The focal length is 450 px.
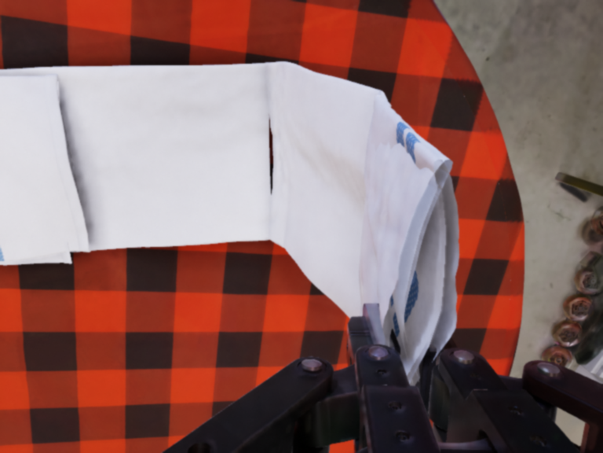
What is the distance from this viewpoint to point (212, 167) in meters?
0.34

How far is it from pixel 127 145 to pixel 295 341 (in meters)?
0.23

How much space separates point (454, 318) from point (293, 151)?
20.9cm

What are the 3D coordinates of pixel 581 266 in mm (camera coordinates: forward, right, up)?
(1455, 912, -129)

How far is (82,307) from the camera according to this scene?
14.82 inches

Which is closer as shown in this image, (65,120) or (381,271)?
(381,271)

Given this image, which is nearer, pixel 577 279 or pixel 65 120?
pixel 65 120

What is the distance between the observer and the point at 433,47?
35.9 cm

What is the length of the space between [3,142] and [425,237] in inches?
11.71

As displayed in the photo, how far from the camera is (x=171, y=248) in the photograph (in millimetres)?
374

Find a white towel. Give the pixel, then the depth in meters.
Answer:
(210,173), 0.347 meters

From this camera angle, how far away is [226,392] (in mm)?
438

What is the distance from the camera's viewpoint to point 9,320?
0.37m

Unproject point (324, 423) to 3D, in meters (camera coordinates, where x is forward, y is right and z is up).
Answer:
(0.112, 0.006, -0.050)

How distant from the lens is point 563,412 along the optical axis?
1.69 meters

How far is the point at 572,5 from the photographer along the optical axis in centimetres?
113.9

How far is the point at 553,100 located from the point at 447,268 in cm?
132.7

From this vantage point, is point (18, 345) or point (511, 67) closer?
point (18, 345)
